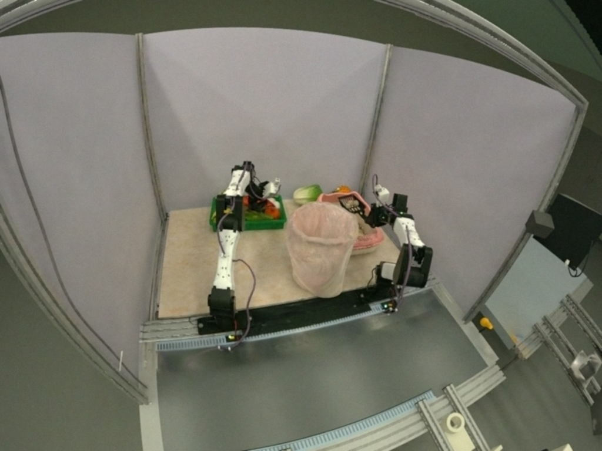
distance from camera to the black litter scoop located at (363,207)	125.1 cm
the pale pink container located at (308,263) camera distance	86.6 cm
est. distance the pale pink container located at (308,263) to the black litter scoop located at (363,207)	51.0 cm
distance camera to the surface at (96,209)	60.1 cm
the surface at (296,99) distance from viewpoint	126.9 cm
